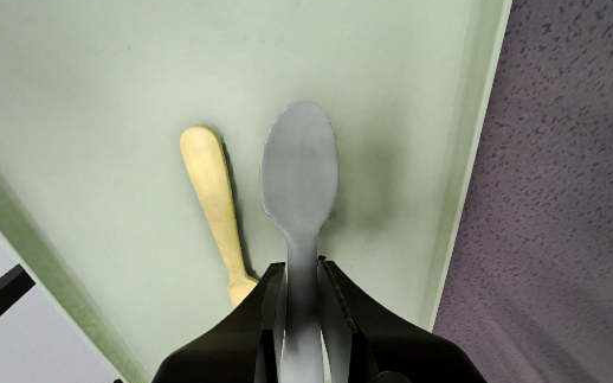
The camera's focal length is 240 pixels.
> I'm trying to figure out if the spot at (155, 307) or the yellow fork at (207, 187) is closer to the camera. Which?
yellow fork at (207, 187)
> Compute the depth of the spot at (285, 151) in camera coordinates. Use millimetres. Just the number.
93
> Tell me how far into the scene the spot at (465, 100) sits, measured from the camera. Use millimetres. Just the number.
124
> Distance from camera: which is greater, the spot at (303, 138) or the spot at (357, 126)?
spot at (357, 126)
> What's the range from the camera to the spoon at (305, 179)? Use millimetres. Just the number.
101
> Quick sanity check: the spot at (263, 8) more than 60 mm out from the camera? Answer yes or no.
Yes.
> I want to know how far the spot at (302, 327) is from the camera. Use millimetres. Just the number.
109
